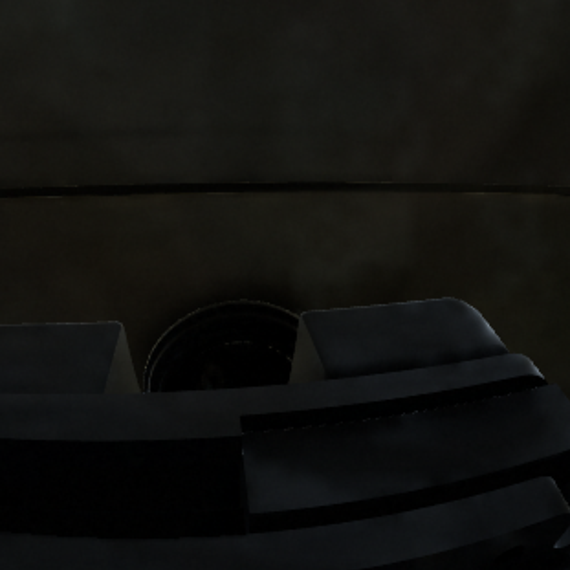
**Question:** Next: the point at (350, 508) or the point at (429, 233), which is closer to the camera?
**Answer:** The point at (350, 508)

**Question:** I'm wondering how far the point at (11, 55) is from the point at (259, 312).
**Answer:** 10.8 cm

**Question:** Which has the larger depth value, the point at (448, 138) or the point at (11, 55)?
**Answer:** The point at (448, 138)

**Question:** Between the point at (396, 402) and the point at (259, 312), which is further from where the shot was taken?
**Answer:** The point at (259, 312)

**Question:** Estimate depth: the point at (173, 52).
**Answer:** 12.9 cm

